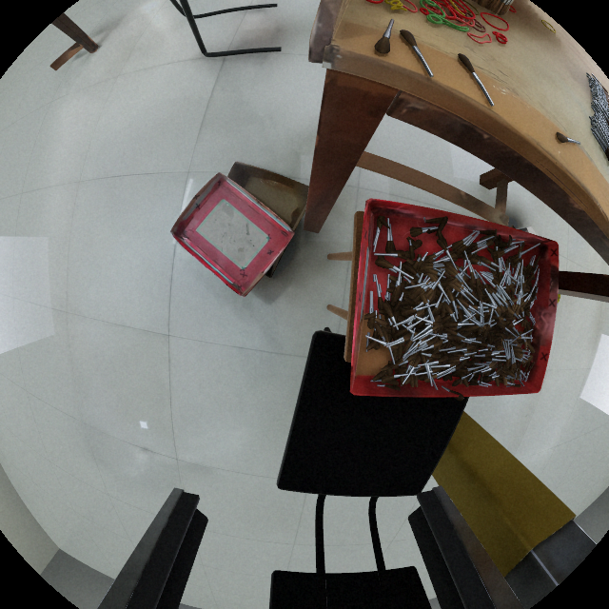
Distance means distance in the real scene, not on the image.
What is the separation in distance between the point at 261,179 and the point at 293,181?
127 millimetres

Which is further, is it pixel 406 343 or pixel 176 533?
pixel 406 343

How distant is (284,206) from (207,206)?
24.8 centimetres

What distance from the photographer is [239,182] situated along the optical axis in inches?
30.94

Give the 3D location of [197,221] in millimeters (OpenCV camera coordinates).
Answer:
(-336, -261, 744)

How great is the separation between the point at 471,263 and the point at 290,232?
0.534 m

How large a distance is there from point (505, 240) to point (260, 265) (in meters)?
0.634

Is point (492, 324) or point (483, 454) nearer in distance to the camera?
point (492, 324)

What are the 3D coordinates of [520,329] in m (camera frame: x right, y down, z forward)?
(0.351, 0.041, 0.320)

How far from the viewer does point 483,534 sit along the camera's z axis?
12.22 inches

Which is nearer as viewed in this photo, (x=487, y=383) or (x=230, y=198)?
(x=487, y=383)

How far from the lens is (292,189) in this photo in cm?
79.9

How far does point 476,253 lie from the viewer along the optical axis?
310 mm

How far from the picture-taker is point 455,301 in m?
0.318

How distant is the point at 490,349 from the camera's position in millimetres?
310

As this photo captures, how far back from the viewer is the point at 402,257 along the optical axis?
31.6 centimetres

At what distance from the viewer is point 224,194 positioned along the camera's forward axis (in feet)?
2.416
